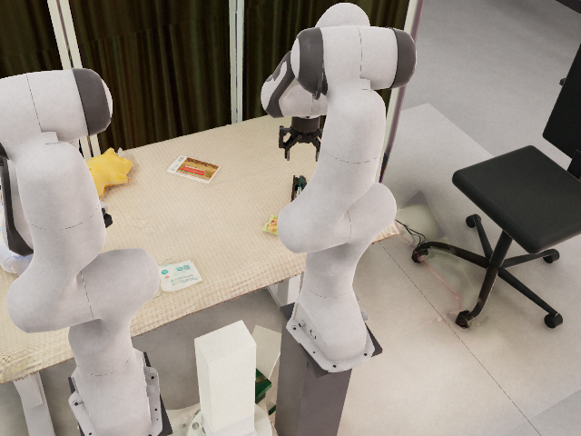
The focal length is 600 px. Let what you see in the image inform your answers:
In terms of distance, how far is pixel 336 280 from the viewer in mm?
1282

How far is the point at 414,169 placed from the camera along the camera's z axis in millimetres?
2990

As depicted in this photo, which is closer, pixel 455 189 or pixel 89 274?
pixel 89 274

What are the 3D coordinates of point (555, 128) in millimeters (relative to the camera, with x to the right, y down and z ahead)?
(1007, -340, 2295)

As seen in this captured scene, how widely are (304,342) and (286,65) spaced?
24.44 inches

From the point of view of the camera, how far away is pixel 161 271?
5.030ft

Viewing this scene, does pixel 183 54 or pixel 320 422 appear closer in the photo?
pixel 320 422

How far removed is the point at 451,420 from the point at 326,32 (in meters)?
1.499

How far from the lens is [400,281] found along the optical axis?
2.460 m

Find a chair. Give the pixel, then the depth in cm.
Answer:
[512,193], 216.5 cm

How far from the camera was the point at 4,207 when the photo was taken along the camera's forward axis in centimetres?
112.7

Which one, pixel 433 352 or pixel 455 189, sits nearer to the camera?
pixel 433 352

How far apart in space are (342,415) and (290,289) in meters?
0.475

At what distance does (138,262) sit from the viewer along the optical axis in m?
1.050

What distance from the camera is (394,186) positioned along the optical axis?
2886 mm

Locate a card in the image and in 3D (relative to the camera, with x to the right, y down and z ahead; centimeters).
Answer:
(204, 175), at (-25.8, -12.7, 181.7)

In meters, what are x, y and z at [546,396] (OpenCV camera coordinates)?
(0.899, 0.625, 2.114)

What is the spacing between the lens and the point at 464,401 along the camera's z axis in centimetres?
208.1

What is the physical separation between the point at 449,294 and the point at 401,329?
28.1cm
